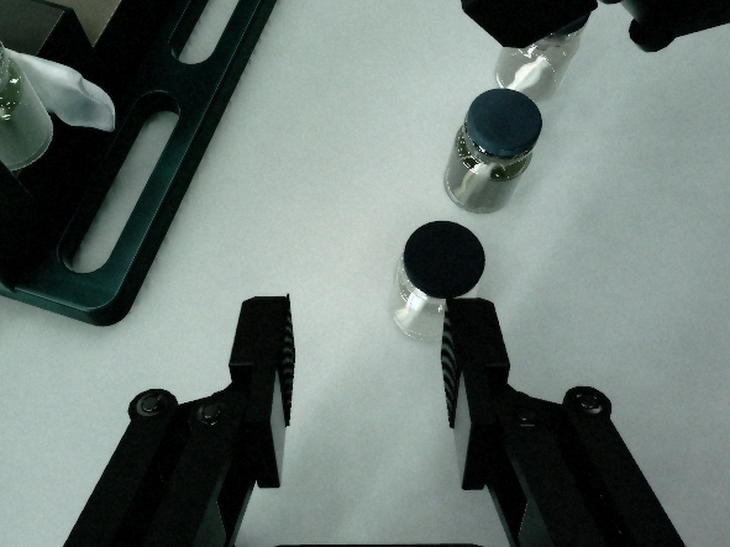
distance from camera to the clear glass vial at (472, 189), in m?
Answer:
0.192 m
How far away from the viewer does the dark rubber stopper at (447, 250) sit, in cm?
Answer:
16.1 cm
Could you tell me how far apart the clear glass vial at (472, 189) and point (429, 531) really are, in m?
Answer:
0.090 m
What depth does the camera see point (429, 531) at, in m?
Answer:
0.168 m
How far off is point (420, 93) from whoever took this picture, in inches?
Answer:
8.6 in
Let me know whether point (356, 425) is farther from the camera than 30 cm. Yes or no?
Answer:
no
